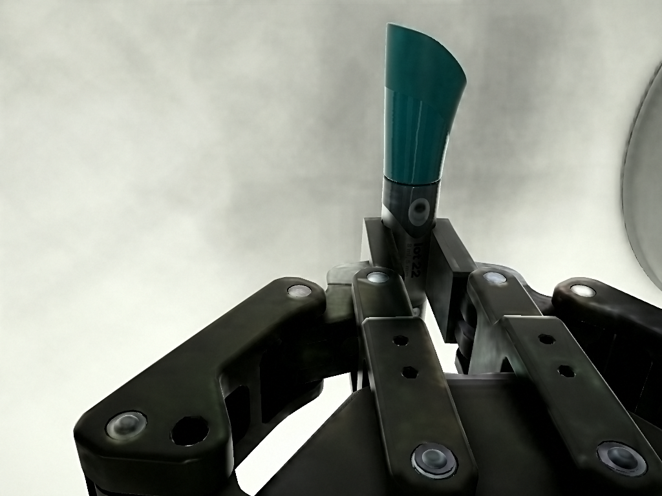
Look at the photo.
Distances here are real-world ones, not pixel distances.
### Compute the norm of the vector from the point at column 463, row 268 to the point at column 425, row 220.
Approx. 2 cm.

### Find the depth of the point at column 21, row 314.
Approx. 23 cm.

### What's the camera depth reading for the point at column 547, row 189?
Approx. 21 cm.

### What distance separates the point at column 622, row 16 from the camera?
Approx. 18 cm.

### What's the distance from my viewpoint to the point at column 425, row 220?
Approx. 15 cm.

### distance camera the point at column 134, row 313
Approx. 23 cm.

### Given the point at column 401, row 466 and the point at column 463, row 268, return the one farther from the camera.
The point at column 463, row 268.

